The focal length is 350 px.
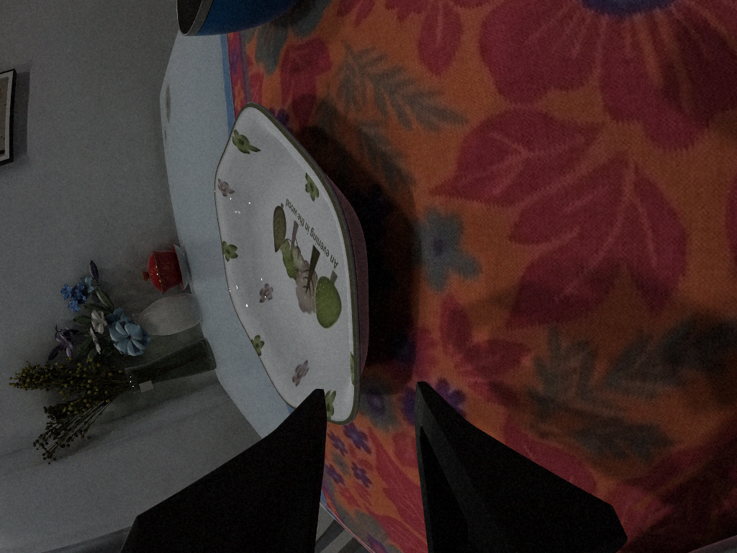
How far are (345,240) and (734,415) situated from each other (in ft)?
0.48

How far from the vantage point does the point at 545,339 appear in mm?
109

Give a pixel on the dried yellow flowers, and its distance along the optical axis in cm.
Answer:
(44, 381), 52.3 cm

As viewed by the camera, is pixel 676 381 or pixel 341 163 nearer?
pixel 676 381

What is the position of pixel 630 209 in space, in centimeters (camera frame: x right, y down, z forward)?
(7.3, -1.9, 7.6)

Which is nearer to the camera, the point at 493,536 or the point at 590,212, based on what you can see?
the point at 493,536

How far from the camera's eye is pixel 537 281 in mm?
107

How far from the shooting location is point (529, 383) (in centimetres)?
11.8

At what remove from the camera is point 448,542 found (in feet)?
0.23

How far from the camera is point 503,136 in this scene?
101mm

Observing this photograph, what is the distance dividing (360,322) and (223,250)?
0.566ft

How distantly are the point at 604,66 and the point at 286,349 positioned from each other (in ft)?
0.84

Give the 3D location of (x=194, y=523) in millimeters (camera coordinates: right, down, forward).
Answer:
(-26, 37, 38)

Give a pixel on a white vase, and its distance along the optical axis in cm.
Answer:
[166, 309], 70.7 cm

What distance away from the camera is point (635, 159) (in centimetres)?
7.0

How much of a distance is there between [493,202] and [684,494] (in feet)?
0.43

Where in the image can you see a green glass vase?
(158, 369)

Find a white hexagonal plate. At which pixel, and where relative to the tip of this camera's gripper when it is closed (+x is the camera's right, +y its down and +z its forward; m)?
(319, 338), offset (-0.034, 0.001, 0.123)

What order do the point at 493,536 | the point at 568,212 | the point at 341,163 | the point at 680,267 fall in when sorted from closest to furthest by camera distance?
the point at 493,536 < the point at 680,267 < the point at 568,212 < the point at 341,163

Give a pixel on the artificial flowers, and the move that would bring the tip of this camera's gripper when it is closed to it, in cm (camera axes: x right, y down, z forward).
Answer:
(129, 336), offset (-53.7, 9.4, 53.0)

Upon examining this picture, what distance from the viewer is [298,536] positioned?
2.95 inches

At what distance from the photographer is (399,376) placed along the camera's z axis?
7.17 inches
